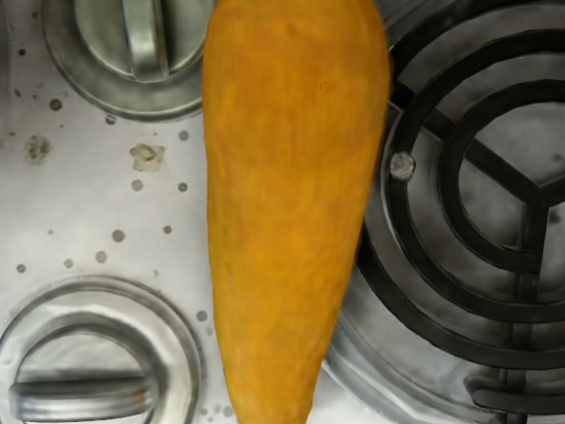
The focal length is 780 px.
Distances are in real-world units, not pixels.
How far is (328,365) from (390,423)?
0.027m

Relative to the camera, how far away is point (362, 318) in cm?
19.5

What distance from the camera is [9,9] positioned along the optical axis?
0.644ft

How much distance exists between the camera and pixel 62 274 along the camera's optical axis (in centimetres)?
20.2

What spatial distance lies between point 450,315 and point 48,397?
0.099 m

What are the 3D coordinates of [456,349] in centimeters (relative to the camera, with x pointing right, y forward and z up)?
(4.1, 18.3, -3.2)

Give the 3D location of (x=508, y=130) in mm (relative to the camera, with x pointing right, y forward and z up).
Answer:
(56, 190, 20)

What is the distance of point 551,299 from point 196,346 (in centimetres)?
9.0

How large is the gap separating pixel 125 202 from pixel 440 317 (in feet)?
0.279

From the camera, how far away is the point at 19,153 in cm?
19.9

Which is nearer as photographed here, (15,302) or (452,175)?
(452,175)

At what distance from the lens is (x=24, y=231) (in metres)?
0.201

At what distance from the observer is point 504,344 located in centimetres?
18.6

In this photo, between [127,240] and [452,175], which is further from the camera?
[127,240]

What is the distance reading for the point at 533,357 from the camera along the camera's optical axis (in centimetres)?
18.3

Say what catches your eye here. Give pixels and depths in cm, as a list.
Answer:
- carrot (304,203): 15.3 cm
- hob knob (73,378): 19.2 cm

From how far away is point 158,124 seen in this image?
0.198 meters
